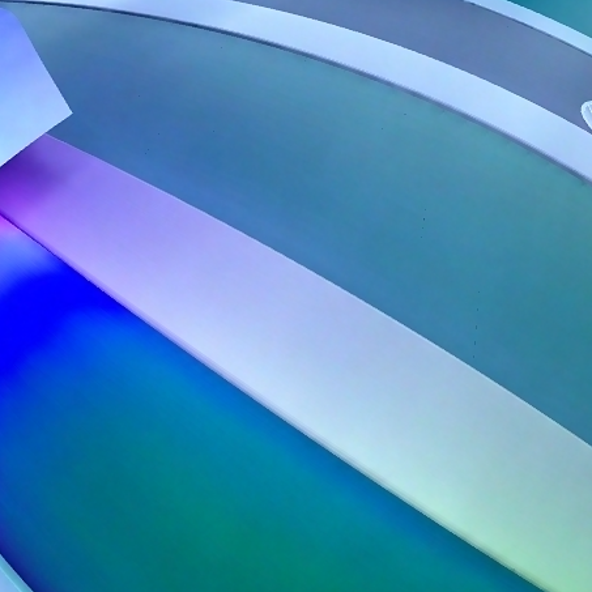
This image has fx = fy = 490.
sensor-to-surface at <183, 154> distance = 192 millimetres
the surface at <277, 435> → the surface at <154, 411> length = 35 millimetres
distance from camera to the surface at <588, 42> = 287 millimetres
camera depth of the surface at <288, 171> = 184 millimetres
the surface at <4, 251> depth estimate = 163 millimetres
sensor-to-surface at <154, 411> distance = 128 millimetres
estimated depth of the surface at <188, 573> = 103 millimetres
